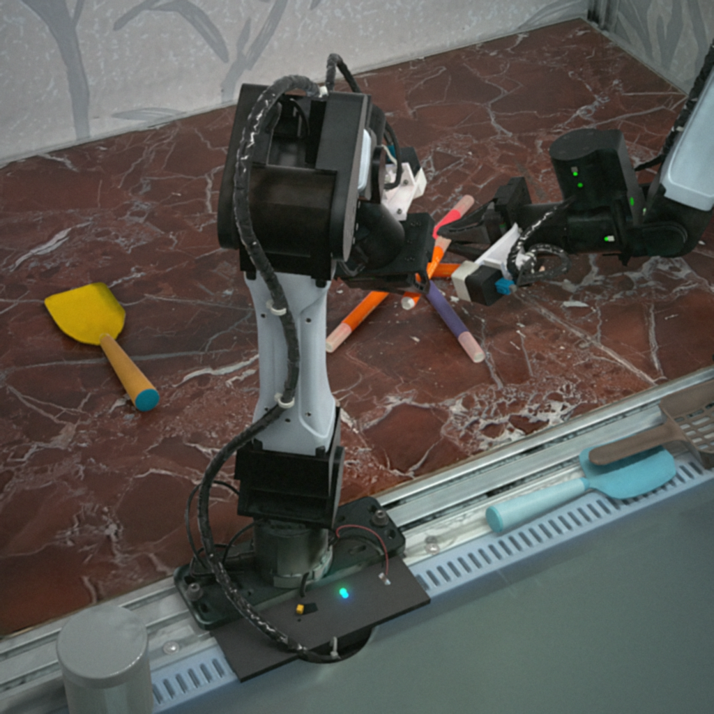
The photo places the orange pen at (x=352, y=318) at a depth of 1.50 meters.
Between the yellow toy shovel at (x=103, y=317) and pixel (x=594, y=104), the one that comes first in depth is the yellow toy shovel at (x=103, y=317).
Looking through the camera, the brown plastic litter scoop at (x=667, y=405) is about 1.40 meters away.
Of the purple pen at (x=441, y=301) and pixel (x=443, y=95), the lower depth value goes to the purple pen at (x=441, y=301).
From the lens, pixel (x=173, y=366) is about 1.46 meters away.
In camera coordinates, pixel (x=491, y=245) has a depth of 1.49 meters.
